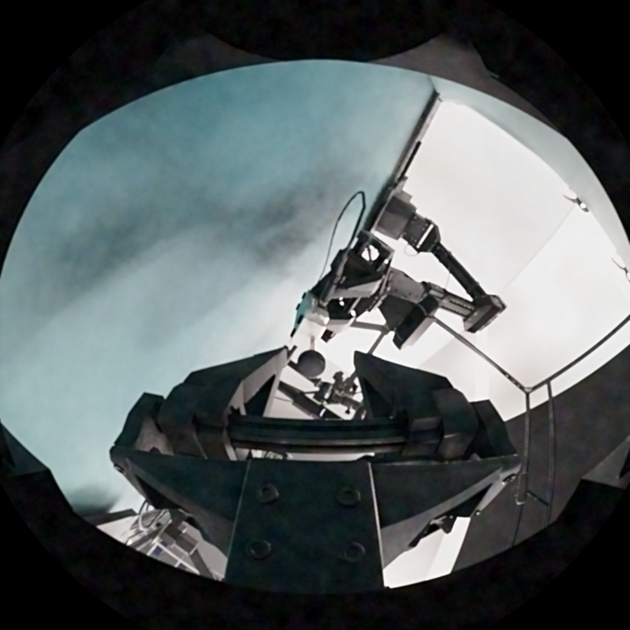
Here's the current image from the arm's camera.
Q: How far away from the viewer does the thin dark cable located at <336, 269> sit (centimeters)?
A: 20.6 centimeters
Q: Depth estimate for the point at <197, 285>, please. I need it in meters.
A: 0.156 meters
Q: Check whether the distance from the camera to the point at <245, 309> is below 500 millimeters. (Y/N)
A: Y
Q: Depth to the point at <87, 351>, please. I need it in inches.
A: 3.4 inches
